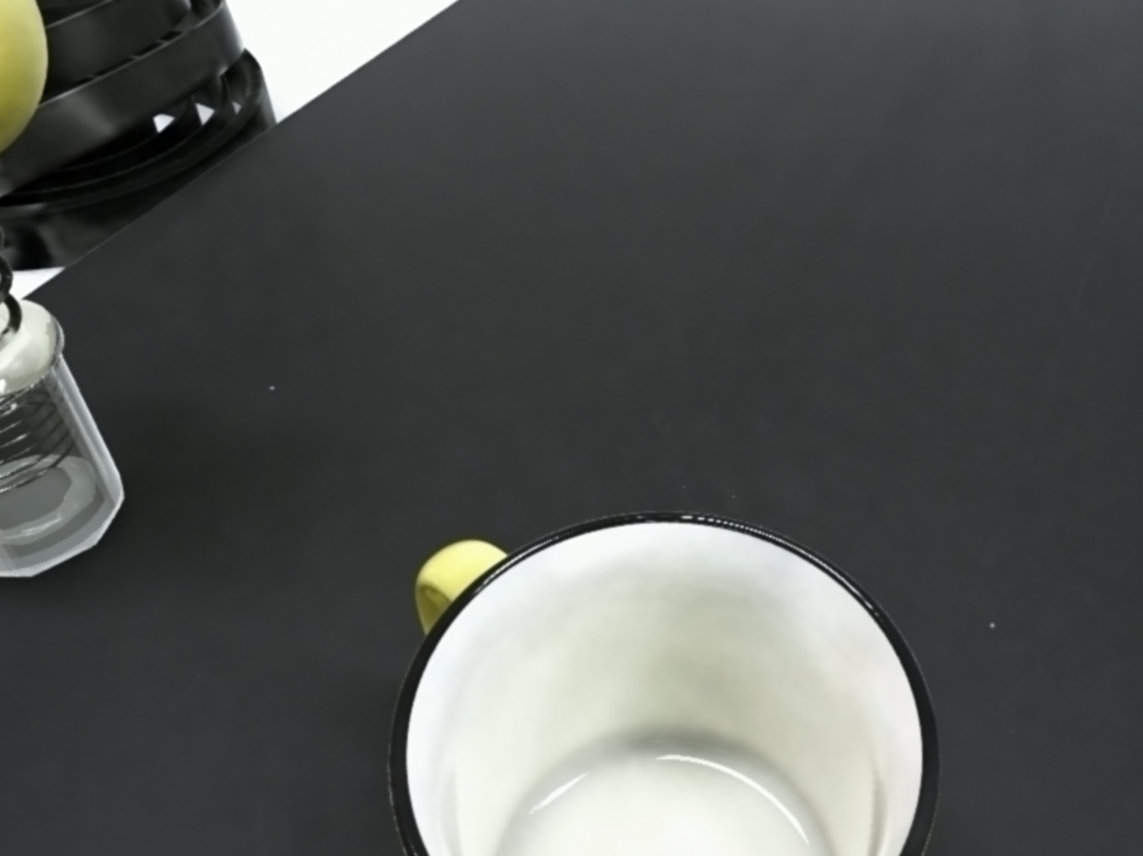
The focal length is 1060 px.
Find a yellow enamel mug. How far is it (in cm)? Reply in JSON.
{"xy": [733, 806], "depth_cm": 25.4}
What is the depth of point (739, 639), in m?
0.236
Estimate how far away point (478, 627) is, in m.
0.208
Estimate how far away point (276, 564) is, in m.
0.323
